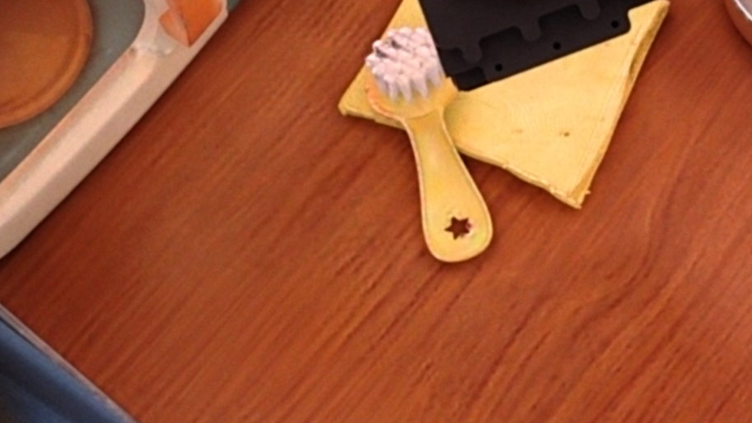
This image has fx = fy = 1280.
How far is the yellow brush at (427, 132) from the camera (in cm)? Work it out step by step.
True size ≈ 9.7 cm
Edges: (387, 34), (477, 254)
Size in pixels = √((477 − 387)² + (254 − 34)²) = 238 px
Distance = focal length × true size ÷ size in pixels = 1280 × 9.7 ÷ 238 = 52.2 cm
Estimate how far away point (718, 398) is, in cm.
48.7
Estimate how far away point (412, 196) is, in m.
0.532
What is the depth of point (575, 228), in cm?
52.0
